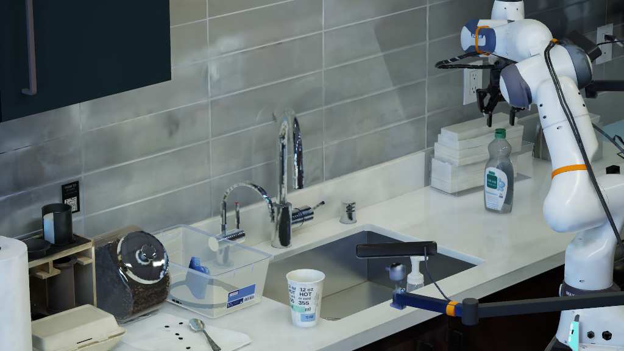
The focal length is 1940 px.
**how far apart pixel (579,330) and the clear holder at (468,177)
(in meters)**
around 0.92 m

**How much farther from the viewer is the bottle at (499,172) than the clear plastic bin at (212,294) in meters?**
around 0.69 m

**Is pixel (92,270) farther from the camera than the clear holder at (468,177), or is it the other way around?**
the clear holder at (468,177)

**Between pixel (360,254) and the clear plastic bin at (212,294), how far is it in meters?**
around 0.48 m

